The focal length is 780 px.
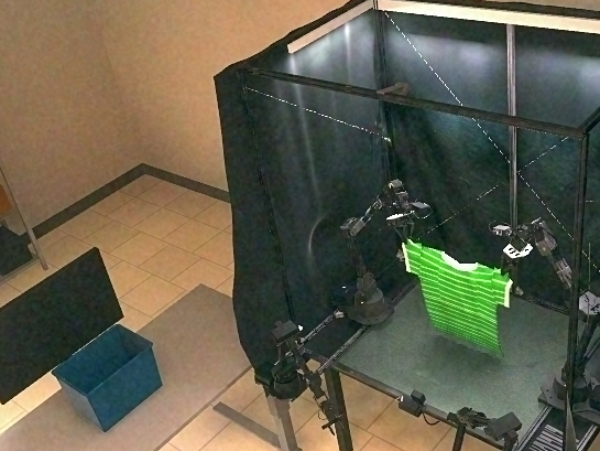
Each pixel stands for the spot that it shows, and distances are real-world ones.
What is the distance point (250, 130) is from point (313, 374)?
915 millimetres

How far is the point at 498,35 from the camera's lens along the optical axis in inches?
110.80

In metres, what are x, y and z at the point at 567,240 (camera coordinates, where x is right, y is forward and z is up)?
(1.057, 3.068, -0.061)

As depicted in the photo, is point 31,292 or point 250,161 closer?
point 250,161

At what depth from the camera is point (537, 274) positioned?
3259 mm

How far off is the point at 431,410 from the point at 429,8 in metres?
1.50

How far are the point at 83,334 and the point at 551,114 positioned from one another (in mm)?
2092

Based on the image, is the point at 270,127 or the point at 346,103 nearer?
the point at 270,127

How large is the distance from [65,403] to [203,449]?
0.88 m

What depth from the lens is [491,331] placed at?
2.96 m

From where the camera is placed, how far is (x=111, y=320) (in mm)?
3414

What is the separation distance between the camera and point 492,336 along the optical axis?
2.98 meters

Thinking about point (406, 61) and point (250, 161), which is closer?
point (250, 161)

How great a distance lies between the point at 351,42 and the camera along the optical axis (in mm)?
3099

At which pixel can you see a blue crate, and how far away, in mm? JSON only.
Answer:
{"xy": [107, 380], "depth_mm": 3060}

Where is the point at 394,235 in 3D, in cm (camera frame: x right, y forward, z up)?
(45.2, 370.4, -4.7)

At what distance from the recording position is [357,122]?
3.24 m

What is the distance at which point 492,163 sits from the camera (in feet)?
10.24
